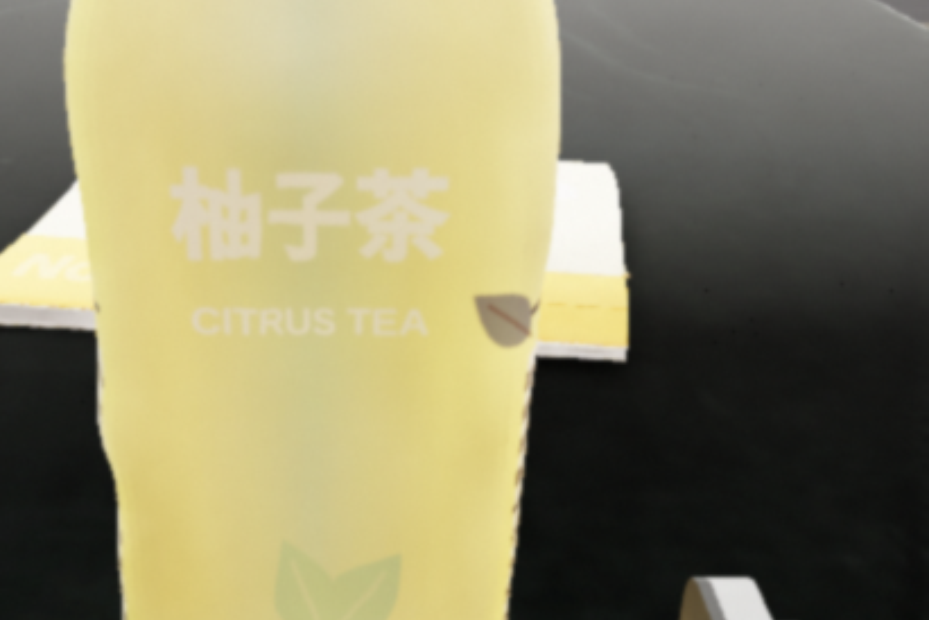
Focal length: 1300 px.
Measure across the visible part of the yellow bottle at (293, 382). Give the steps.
Actual size: about 5.7 cm
Opposite edges: (100, 382), (533, 382)
Size in pixels = 533 - 100 = 433 px
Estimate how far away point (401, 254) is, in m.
0.16
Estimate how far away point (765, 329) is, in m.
0.42
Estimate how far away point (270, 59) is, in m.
0.15
